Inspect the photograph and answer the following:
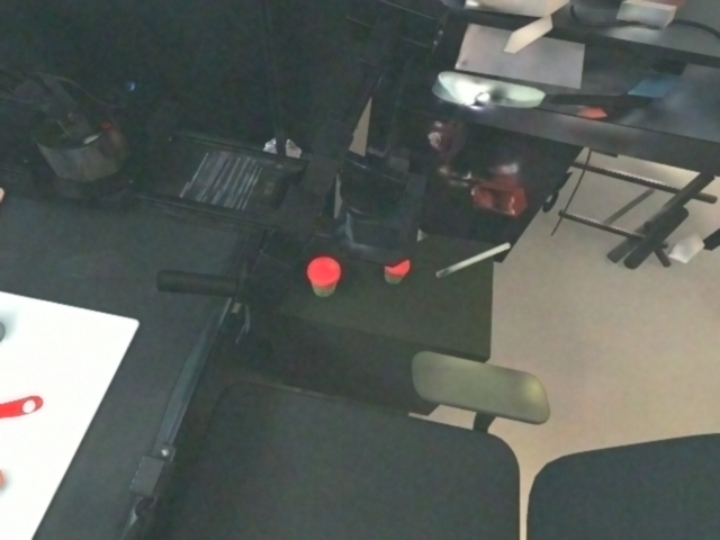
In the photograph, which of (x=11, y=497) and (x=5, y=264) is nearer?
(x=11, y=497)

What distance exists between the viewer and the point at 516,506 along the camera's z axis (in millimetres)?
729

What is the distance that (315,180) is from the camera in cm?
41.8

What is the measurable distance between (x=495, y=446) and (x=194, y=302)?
0.59 metres

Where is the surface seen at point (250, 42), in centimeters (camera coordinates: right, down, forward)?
(-17.7, -36.7, 68.0)

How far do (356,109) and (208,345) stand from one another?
0.42m

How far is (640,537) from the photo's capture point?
506 mm

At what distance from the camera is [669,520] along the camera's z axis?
0.48 m

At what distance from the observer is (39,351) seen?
24.56 inches

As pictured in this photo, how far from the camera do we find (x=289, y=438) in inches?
29.60

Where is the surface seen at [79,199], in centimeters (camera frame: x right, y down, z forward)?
(-47.7, -11.9, 71.7)

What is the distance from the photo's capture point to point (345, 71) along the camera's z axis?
75.2 cm

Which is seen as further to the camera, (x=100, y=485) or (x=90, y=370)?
(x=90, y=370)

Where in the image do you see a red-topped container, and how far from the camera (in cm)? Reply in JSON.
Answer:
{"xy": [324, 267], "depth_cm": 85.3}

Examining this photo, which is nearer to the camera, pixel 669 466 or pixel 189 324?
pixel 669 466

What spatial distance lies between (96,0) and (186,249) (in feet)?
1.48

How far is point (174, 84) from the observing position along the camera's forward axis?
865 millimetres

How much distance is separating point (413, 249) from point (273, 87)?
0.36m
